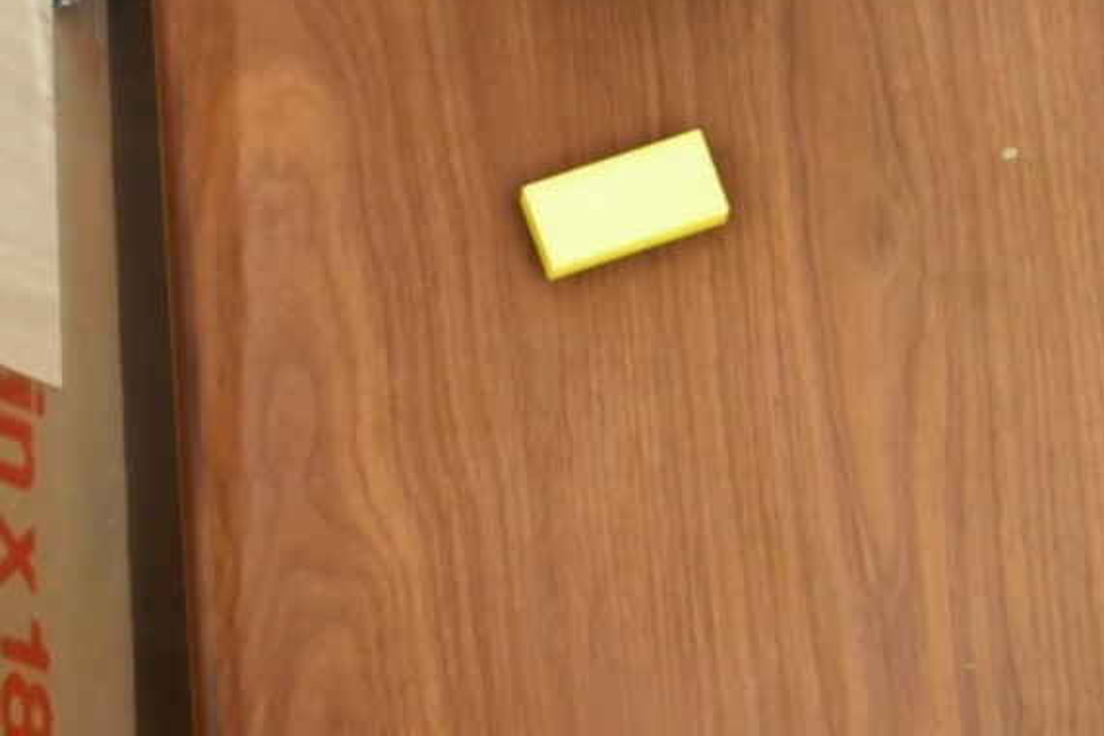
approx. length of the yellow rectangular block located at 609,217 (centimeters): 6
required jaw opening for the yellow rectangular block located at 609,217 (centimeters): 3
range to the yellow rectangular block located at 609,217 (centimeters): 160
